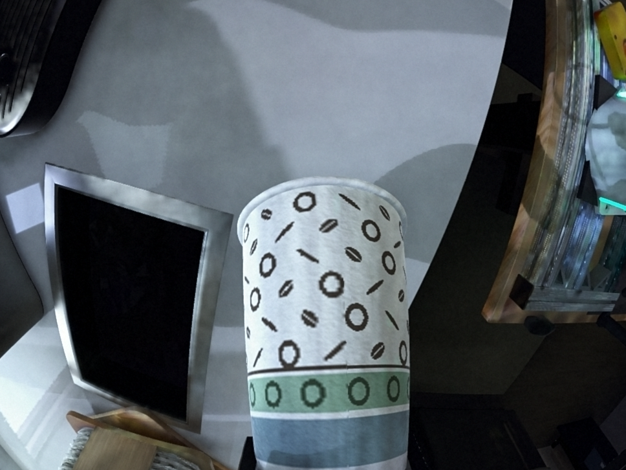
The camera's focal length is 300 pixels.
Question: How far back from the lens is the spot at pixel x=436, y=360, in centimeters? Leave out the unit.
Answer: 138.0

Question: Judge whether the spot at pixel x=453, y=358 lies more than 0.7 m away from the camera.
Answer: Yes.

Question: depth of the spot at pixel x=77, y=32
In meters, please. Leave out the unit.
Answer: 0.137

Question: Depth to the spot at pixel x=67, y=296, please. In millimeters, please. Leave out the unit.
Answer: 234

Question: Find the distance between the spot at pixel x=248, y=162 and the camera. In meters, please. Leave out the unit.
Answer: 0.193

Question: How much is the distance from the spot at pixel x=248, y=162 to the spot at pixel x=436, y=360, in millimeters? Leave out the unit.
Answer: 1545

